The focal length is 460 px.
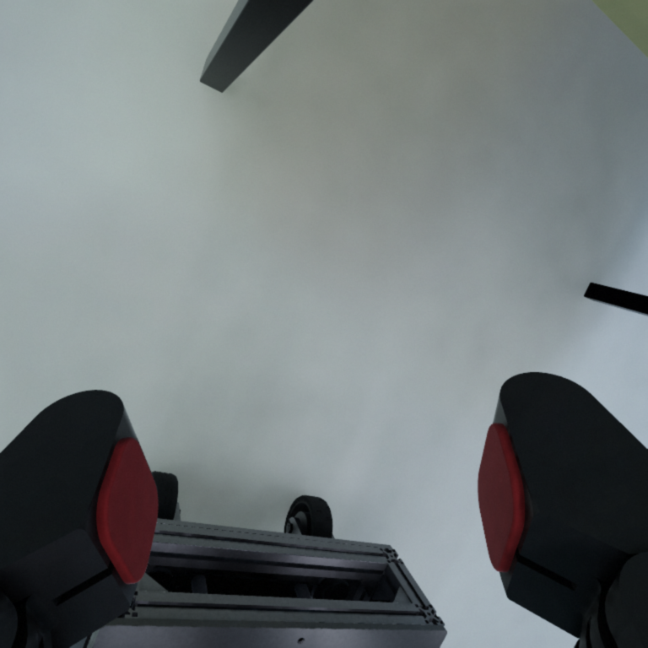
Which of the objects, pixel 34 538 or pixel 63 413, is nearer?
pixel 34 538

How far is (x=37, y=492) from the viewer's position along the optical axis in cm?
10.8

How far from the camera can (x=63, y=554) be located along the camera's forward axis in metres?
0.101

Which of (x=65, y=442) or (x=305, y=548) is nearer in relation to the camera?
(x=65, y=442)

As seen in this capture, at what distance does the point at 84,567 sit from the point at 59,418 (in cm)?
4.1

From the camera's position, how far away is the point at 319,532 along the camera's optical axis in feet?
3.034

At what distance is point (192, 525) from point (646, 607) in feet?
2.389

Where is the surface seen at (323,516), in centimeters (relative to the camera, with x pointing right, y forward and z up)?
(-0.1, 94.6, -39.6)

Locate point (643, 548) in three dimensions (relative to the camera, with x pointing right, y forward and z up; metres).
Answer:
(0.063, 0.090, -0.044)

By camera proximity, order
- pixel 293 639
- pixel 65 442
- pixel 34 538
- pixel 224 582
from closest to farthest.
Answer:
pixel 34 538, pixel 65 442, pixel 293 639, pixel 224 582

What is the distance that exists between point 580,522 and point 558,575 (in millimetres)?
20

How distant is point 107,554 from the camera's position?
0.362 ft

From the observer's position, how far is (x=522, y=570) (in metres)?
0.110

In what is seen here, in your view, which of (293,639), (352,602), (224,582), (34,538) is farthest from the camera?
(224,582)

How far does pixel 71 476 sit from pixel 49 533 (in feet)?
0.049

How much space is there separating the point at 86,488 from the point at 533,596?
0.363 ft

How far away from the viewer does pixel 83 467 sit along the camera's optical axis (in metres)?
0.113

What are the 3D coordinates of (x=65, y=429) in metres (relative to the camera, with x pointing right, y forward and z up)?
(-0.070, 0.124, -0.029)

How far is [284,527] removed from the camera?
1027 mm

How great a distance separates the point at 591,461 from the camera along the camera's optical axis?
0.108 m

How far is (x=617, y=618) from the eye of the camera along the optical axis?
0.271 feet

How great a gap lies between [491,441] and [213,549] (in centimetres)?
67.0

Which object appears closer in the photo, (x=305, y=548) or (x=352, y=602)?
(x=352, y=602)
